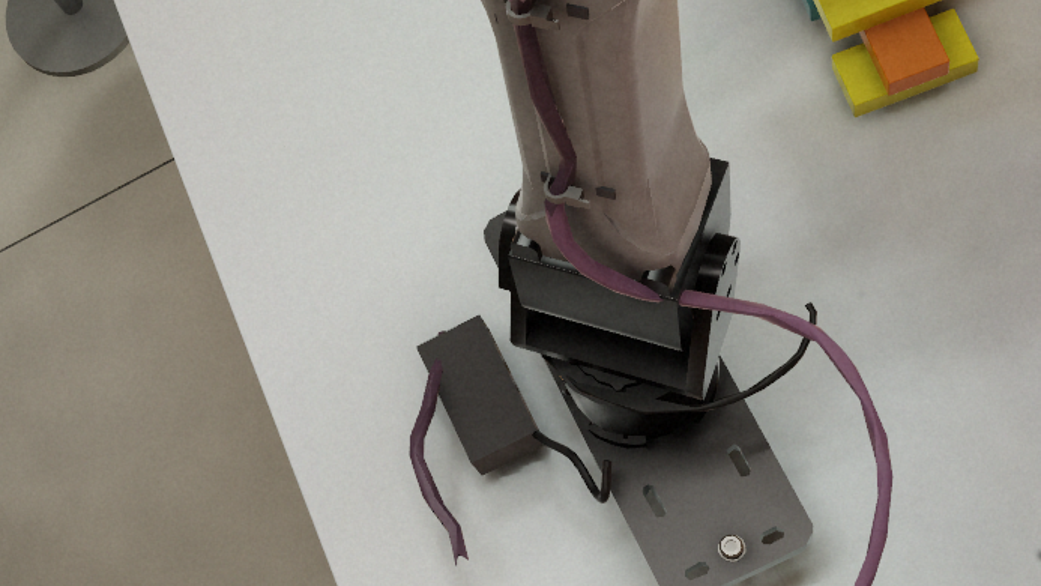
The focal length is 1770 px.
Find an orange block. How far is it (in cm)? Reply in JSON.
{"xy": [894, 51], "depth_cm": 82.0}
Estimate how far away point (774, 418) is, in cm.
81.3
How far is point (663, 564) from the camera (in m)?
0.759
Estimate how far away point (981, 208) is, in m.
0.814
